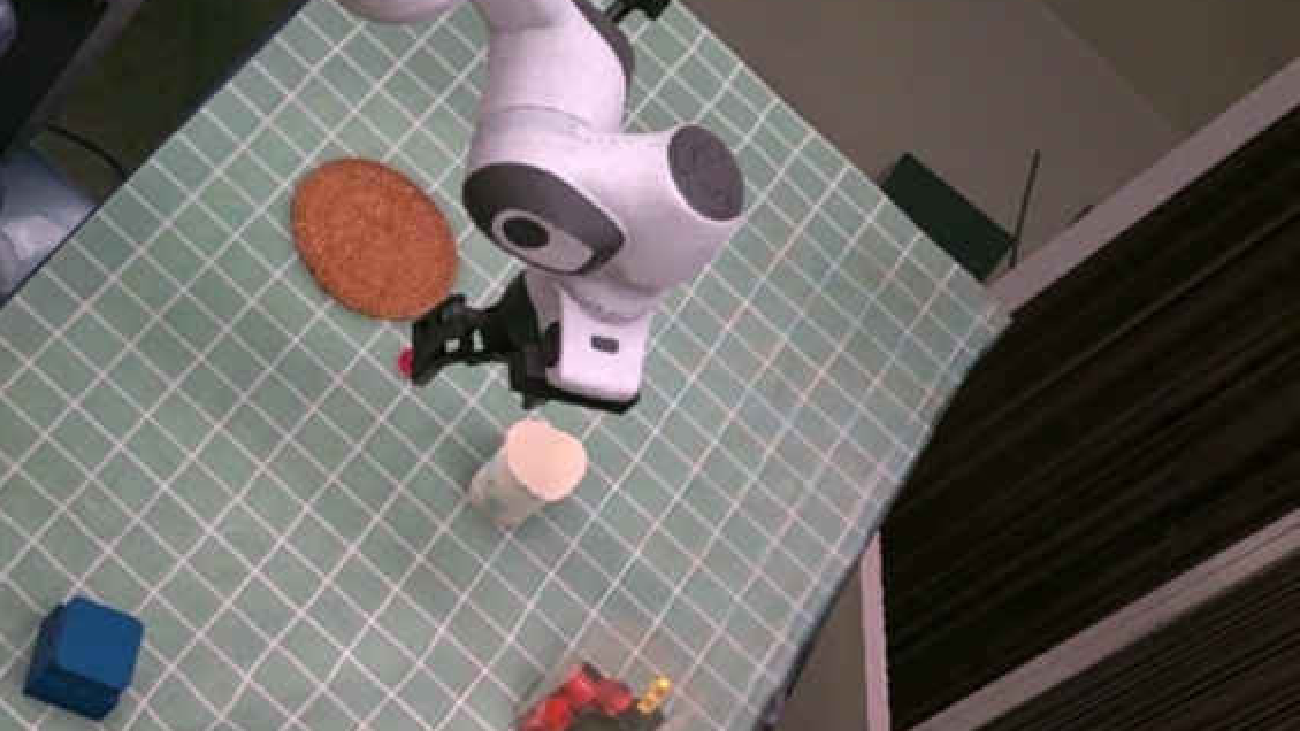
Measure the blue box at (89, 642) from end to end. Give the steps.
Real size ≈ 8.4 cm
Edge pixels: (65, 710), (103, 604)
Size in pixels = √((103 − 65)² + (710 − 604)²) = 113 px
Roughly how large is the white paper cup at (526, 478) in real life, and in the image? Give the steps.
Real size ≈ 9.5 cm
Edge pixels: (493, 524), (561, 432)
Size in pixels = √((561 − 493)² + (524 − 432)²) = 114 px
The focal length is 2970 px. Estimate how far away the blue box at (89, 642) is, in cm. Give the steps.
Distance = focal length × real size / size in pixels = 2970 × 8.4 / 113 = 220.8 cm
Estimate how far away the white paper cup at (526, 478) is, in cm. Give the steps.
Distance = focal length × real size / size in pixels = 2970 × 9.5 / 114 = 247.5 cm
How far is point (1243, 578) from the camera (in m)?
2.93
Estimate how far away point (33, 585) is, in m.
2.21
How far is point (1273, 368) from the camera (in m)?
3.00
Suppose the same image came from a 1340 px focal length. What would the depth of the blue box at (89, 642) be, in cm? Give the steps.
Distance = focal length × real size / size in pixels = 1340 × 8.4 / 113 = 99.6 cm
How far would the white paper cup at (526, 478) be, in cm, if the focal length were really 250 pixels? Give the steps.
Distance = focal length × real size / size in pixels = 250 × 9.5 / 114 = 20.8 cm
